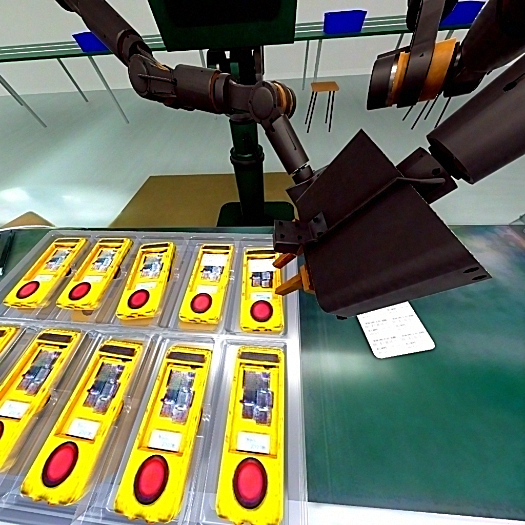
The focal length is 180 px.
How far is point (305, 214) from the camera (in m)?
0.185
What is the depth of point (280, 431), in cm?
18.2
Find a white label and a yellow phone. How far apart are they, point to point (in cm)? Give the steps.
White label: pixel (260, 263), depth ≈ 30.1 cm
Yellow phone: pixel (215, 282), depth ≈ 28.8 cm
Offset in the image plane ≈ 8.0 cm
Depth offset = 30.1 − 28.8 = 1.3 cm
Distance = √(offset in the image plane² + depth offset²) = √(8.0² + 1.3²) = 8.1 cm
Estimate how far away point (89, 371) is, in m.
0.223
